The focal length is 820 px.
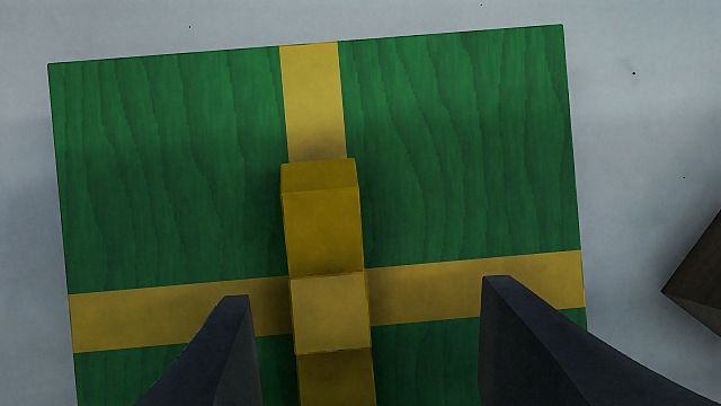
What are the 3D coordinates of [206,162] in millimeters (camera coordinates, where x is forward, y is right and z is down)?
(140, -26, -7)

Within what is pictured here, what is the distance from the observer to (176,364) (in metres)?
0.10

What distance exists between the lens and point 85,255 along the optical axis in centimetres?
14.0

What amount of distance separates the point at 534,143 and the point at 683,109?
0.08 m

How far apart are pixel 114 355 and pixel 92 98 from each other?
0.144 feet

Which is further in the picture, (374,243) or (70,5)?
(70,5)

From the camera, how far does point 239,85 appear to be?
140 millimetres

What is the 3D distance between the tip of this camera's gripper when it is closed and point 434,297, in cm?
2.1

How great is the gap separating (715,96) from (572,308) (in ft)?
0.31

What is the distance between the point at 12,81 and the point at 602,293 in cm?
15.5

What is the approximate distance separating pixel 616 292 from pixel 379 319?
0.294ft

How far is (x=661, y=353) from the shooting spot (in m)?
0.21

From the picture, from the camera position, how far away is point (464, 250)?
142 millimetres

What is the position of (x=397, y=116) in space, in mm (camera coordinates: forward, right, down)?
(141, 6, -15)

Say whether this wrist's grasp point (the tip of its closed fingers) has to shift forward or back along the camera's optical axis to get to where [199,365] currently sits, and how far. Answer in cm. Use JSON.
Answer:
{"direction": "back", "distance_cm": 3.0}

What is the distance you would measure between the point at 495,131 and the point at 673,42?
0.294 ft

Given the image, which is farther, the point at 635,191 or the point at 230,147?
the point at 635,191

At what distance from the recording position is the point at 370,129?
14.1 centimetres

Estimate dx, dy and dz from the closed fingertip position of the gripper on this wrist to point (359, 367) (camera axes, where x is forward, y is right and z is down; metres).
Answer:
(0.004, -0.002, 0.005)

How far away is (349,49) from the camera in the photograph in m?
0.14

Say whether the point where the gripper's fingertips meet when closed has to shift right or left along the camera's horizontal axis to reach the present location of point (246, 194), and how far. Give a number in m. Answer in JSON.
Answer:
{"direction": "left", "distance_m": 0.021}

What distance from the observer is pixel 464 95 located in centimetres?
14.2

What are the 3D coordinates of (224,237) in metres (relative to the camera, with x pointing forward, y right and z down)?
(0.140, -0.023, 0.006)

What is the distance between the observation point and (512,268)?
0.14m

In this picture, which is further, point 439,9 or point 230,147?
point 439,9
